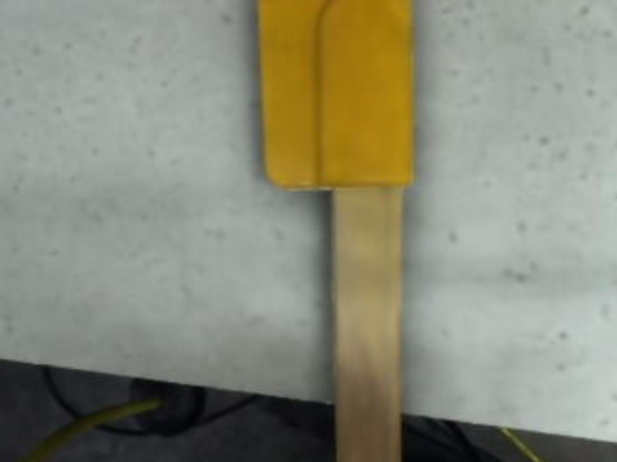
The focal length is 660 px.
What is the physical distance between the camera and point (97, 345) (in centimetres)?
17.3

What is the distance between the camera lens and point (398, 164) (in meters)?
0.155

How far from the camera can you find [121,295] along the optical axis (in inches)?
6.79

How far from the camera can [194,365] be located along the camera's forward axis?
17.0cm

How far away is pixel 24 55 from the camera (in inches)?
6.99

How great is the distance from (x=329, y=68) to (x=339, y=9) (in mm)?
14

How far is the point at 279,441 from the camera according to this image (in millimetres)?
1034

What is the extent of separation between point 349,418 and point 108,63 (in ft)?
0.349

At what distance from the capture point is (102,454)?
3.503 ft

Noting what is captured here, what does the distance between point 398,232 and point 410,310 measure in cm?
2.1

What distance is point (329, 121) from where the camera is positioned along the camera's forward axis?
15.8 centimetres

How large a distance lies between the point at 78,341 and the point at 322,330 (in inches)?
2.46

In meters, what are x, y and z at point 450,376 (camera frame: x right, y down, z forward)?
(0.036, 0.037, 0.162)

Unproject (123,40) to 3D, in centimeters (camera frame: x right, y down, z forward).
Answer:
(-4.5, -4.7, 17.5)
